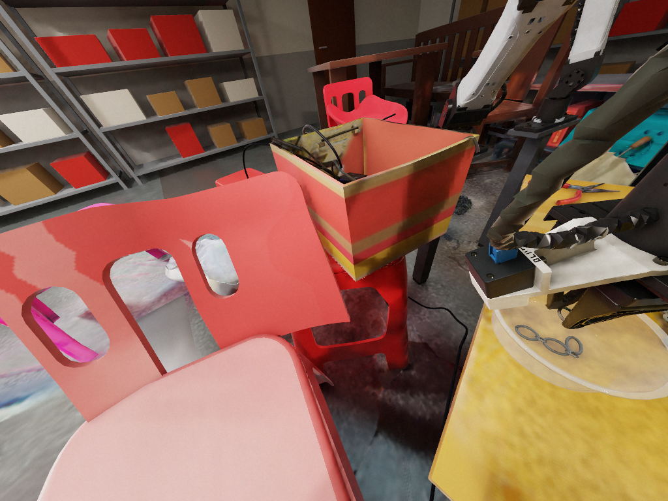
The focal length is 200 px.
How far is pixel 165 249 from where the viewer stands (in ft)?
1.05

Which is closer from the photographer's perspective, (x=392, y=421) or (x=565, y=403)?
(x=565, y=403)

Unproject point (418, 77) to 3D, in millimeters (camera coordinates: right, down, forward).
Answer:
(631, -1288, 1494)

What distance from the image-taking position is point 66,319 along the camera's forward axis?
0.98m

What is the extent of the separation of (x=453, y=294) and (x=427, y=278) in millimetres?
114

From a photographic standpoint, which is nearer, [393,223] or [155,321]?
[393,223]

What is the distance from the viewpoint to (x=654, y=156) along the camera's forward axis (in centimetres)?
81.6

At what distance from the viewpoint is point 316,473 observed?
236 mm

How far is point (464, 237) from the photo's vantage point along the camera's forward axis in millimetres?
1038

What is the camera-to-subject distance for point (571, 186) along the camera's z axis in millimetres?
389

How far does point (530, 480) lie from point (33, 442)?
4.124 feet

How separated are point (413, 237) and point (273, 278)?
26.0 cm

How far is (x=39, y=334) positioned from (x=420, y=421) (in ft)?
2.55

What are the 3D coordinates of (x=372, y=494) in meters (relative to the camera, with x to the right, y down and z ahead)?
(0.088, 0.563, 0.463)

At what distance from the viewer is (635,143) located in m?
1.01

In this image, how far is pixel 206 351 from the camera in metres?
0.77

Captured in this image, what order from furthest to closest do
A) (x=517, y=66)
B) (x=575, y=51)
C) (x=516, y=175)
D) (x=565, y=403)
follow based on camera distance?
1. (x=517, y=66)
2. (x=516, y=175)
3. (x=575, y=51)
4. (x=565, y=403)
